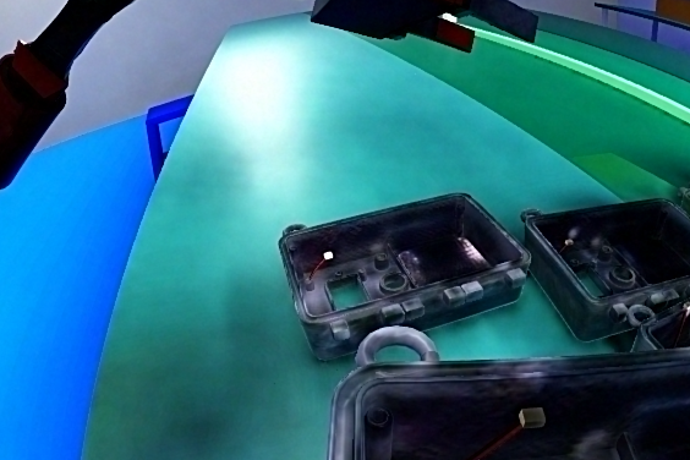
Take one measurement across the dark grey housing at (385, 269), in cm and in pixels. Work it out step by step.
Physical span ~ 13.8 cm
Opposite edges: (292, 297), (511, 234)
Span in pixels = sqrt((511 - 292)**2 + (297 - 234)**2) = 228 px
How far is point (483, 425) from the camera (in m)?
0.094
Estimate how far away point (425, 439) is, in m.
0.097
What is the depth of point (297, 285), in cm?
24.4
